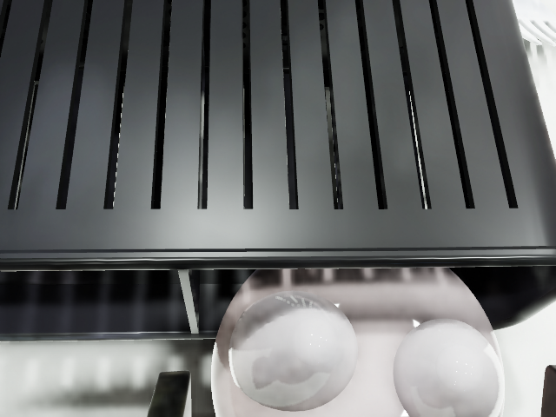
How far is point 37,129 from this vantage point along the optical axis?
0.142m

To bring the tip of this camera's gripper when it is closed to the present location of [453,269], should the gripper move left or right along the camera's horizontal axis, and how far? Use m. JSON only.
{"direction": "right", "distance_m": 0.033}

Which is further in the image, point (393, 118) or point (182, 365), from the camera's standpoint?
point (182, 365)

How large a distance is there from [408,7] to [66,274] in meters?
0.123

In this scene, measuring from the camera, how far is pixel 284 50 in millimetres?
215

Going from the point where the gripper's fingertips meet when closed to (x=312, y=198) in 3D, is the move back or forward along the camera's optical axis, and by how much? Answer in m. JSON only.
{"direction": "back", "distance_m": 0.026}

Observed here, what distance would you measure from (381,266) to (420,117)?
0.133 ft

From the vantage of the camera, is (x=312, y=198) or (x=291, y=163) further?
(x=291, y=163)

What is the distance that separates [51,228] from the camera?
0.431 ft

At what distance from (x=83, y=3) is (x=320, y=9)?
0.074m

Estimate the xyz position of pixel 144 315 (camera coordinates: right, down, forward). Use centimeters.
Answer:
(-3.9, 3.1, 18.3)

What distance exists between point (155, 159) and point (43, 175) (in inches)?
0.96

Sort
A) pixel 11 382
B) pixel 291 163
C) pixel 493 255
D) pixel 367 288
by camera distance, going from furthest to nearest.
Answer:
pixel 291 163 → pixel 11 382 → pixel 367 288 → pixel 493 255

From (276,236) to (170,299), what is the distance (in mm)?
63

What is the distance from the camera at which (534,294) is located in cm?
16.8

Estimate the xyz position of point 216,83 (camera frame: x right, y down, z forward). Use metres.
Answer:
(-0.015, -0.030, 0.151)

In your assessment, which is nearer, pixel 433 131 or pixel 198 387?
pixel 433 131

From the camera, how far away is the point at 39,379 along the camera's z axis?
182 mm

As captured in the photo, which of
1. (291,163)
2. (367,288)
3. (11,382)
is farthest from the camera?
(291,163)

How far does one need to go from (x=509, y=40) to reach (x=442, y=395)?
0.304 feet

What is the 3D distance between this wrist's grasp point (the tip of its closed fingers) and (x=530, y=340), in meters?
0.067

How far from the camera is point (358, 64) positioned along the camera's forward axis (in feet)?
0.515

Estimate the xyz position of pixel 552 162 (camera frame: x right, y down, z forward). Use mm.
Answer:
(66, -11, 151)

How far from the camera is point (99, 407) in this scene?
17.8 cm

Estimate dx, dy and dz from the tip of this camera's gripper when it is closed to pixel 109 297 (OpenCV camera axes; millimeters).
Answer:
(-70, -19, 19)

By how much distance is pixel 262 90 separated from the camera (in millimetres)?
151

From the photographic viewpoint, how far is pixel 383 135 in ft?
0.486
